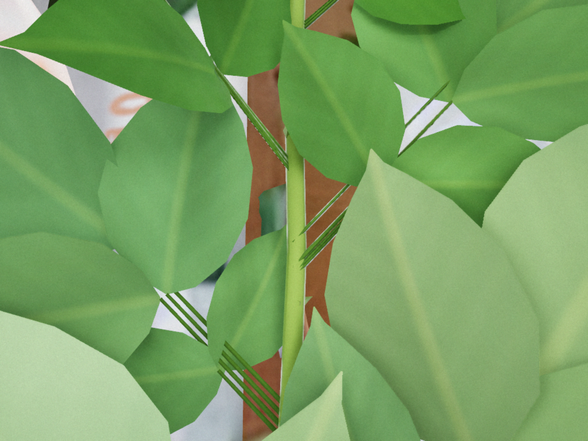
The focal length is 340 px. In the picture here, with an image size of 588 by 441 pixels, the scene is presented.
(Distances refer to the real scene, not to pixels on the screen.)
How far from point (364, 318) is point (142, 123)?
5.5 cm

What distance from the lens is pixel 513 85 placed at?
0.238 ft

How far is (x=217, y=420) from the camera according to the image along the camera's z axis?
0.537 ft

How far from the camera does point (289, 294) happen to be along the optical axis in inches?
2.70

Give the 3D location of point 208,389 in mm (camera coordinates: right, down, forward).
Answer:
(-16, 32, 65)

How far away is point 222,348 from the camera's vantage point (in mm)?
66

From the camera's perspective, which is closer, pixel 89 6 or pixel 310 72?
pixel 89 6

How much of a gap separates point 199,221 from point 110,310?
22 mm

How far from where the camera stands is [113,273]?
0.06 metres

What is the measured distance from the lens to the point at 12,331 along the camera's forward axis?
0.153ft

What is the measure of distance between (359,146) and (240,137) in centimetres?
2.5

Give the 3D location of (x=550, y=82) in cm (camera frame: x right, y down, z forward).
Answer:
(5.3, -2.8, 7.0)

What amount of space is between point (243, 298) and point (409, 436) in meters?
0.04

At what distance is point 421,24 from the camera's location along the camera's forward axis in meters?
0.08

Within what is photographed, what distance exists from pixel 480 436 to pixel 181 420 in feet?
0.17

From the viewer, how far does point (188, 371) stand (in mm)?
65

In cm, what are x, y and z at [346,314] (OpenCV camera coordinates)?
(1.0, 1.7, 6.3)

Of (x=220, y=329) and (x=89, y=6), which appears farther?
(x=220, y=329)

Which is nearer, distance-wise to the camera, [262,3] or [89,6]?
[89,6]

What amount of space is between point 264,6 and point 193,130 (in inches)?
1.40

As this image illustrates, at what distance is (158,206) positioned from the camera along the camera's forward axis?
0.213 feet
